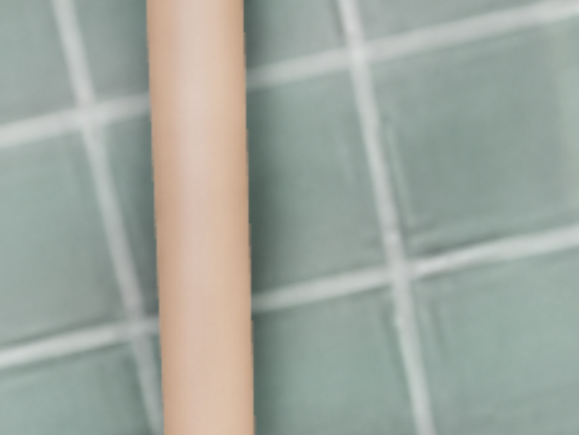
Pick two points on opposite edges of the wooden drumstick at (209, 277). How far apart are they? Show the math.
Real size ≈ 1.5 cm
Edges: (159, 279), (250, 276)
Size in the image = √((250 - 159)² + (279 - 276)²) = 91 px
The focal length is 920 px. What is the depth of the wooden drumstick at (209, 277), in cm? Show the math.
Distance = focal length × real size / size in the image = 920 × 1.5 / 91 = 15.2 cm
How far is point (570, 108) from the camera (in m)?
0.160
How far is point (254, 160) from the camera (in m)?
0.162
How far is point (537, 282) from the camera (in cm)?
16.4
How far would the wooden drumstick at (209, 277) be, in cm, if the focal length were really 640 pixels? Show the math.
Distance = focal length × real size / size in the image = 640 × 1.5 / 91 = 10.5 cm
